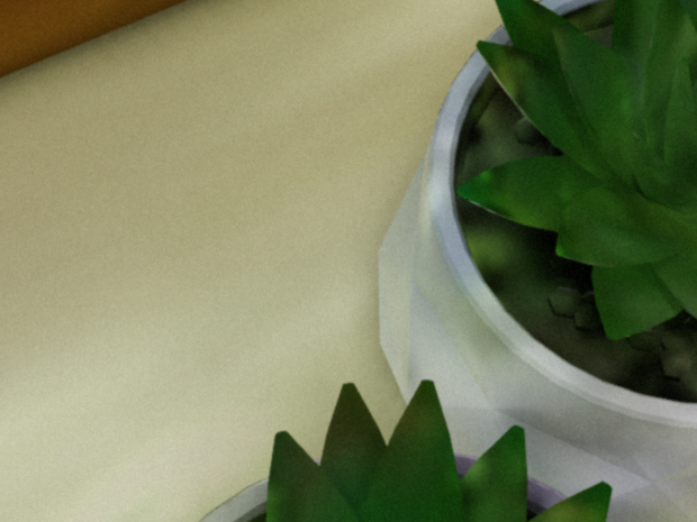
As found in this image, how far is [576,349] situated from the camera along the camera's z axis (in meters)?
0.125

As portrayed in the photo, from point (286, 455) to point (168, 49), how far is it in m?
0.106

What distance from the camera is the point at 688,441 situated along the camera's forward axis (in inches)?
4.68

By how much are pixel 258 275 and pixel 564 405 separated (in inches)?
2.50

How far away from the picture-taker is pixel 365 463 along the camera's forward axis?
106 millimetres

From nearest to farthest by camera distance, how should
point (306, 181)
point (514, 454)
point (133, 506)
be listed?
point (514, 454) < point (133, 506) < point (306, 181)

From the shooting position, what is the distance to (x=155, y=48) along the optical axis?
0.191m

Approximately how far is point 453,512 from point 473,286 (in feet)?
0.095

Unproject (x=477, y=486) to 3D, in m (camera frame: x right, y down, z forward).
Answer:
(0.011, 0.019, 0.104)

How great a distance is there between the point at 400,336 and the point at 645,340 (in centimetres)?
3.3

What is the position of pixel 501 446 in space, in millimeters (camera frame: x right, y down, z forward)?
(13, 16, 104)

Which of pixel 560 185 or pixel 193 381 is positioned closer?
pixel 560 185

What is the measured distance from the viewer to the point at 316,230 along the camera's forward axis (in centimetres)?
17.6

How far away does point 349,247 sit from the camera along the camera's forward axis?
0.573 feet

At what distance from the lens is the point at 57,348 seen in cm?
16.9

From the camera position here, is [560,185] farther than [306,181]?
No

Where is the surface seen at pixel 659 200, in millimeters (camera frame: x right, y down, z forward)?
(30, -6, 119)

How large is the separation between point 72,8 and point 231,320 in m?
0.054

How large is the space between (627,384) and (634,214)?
0.017 meters

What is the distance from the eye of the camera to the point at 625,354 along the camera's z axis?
12.5 cm

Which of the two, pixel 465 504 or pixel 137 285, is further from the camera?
pixel 137 285

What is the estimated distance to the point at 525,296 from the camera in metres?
0.128

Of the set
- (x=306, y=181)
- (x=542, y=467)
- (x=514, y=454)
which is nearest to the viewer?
(x=514, y=454)
